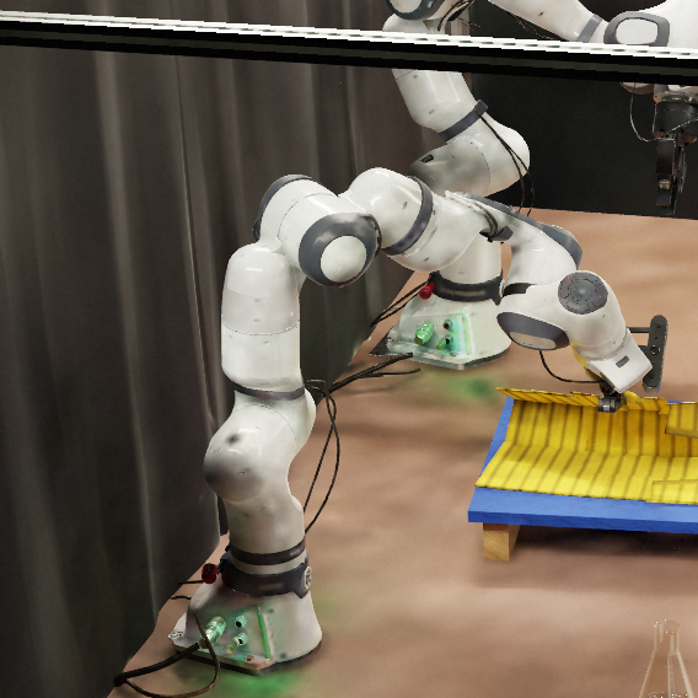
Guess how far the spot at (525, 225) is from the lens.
13.3 ft
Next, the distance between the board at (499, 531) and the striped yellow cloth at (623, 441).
0.9 ft
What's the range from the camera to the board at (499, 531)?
14.2 ft
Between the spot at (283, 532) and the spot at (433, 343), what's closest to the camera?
The spot at (283, 532)
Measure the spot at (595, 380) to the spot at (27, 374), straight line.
3.1 ft
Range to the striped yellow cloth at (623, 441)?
14.5 ft
